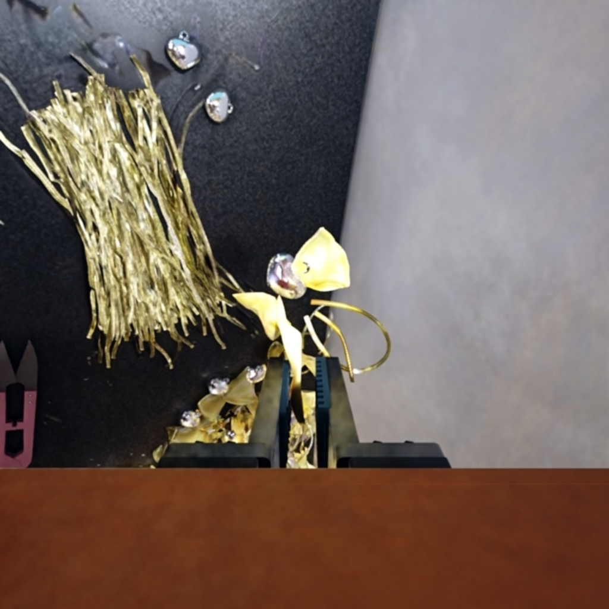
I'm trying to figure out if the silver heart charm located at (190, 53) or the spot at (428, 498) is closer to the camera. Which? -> The spot at (428, 498), it seems.
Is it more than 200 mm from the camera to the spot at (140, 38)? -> yes
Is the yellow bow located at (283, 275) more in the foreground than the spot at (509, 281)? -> yes
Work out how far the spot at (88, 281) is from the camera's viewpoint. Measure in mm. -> I'd estimate 295 mm.
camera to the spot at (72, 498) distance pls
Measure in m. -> Somewhere near 0.096 m.
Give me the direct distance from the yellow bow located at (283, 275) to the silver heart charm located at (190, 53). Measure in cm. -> Around 14.1 cm, point to point.
